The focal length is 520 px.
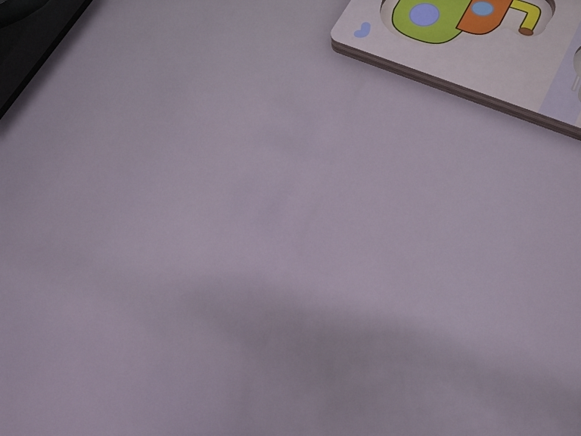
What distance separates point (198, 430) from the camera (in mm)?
137

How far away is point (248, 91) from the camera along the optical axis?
17.7cm

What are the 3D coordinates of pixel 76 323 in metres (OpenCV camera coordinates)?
(-0.063, 0.031, 0.152)

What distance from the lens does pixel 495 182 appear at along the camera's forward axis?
0.155 metres

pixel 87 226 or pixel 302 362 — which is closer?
pixel 302 362

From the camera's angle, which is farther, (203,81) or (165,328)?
(203,81)

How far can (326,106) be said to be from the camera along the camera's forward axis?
172 millimetres

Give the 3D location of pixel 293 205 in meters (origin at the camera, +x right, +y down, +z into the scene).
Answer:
(0.001, -0.004, 0.159)

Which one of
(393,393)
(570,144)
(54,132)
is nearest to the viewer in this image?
(393,393)

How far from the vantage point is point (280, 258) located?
153 mm

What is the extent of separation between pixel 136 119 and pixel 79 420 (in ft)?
0.315

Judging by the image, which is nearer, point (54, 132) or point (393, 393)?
point (393, 393)

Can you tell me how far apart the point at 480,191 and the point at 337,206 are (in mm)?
42

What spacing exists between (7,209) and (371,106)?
0.406 ft

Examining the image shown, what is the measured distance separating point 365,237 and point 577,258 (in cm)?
5.8

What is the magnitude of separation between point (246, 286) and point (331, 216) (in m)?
0.033

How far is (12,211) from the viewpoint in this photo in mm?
169

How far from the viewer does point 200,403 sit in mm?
140

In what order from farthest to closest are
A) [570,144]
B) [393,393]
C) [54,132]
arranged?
[54,132]
[570,144]
[393,393]

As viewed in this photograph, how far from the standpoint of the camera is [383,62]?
0.564 feet

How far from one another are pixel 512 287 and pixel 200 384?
9.0cm

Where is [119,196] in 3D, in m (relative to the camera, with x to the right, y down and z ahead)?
(-0.055, -0.007, 0.167)

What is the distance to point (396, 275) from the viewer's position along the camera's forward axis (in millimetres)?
147
